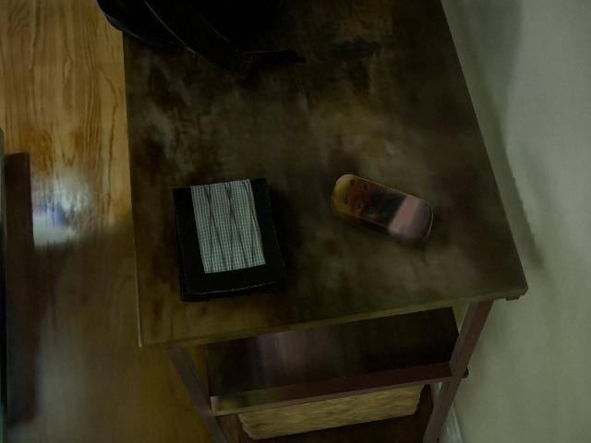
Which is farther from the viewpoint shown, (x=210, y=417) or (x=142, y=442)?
(x=142, y=442)

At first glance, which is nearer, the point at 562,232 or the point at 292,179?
the point at 562,232

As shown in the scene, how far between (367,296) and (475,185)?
157mm

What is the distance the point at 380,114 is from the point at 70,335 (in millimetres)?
941

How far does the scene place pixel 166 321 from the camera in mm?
745

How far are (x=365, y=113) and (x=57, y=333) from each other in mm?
947

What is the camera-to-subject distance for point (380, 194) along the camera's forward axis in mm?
774

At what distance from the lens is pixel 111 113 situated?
5.942ft

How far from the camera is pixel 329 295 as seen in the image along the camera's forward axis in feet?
2.460

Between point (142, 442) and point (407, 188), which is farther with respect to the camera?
point (142, 442)

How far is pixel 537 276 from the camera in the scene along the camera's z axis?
799 mm

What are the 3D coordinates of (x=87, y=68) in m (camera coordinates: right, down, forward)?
(-0.470, -0.345, 1.875)

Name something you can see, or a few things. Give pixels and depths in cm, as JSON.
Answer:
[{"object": "rounded oblong gadget", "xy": [404, 226], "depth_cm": 75.6}, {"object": "black wallet", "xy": [227, 265], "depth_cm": 74.3}]

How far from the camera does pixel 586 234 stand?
66.1 cm

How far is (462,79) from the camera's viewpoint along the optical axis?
0.858m

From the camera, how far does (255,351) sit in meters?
1.068

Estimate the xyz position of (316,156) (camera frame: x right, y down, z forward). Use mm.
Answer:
(21, -64, 822)

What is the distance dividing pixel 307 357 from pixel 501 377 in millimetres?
242
